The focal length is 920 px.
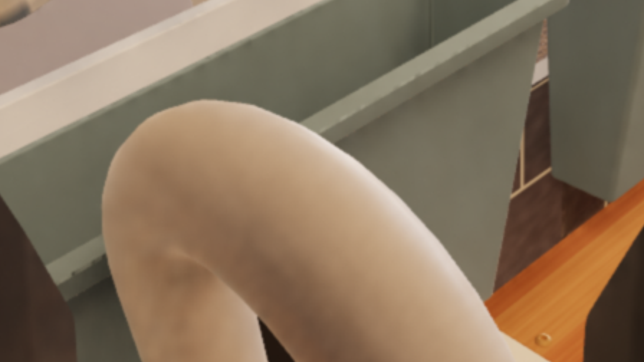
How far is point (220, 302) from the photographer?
0.605ft

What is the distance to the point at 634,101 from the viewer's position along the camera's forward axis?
13.92 inches

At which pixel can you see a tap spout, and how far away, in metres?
(217,234), 0.131 metres

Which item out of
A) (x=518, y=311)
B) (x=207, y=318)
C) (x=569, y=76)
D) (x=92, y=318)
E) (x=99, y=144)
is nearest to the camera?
(x=207, y=318)

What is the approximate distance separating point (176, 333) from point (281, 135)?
66mm

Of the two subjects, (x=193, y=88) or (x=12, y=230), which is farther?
(x=193, y=88)

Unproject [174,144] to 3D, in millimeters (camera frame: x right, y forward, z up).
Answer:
(-23, 142, 6)

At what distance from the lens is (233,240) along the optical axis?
12.9 centimetres

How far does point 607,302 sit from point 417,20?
235 mm

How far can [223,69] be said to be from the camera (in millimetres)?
266

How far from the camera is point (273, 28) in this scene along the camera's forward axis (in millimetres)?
273

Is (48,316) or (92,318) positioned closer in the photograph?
(48,316)

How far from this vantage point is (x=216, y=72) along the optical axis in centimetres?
26.5

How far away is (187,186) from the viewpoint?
0.136m

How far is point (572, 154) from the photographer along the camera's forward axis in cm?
39.3

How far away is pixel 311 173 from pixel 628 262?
0.056 meters

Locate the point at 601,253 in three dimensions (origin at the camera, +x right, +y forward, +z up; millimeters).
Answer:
(133, 437, -34)
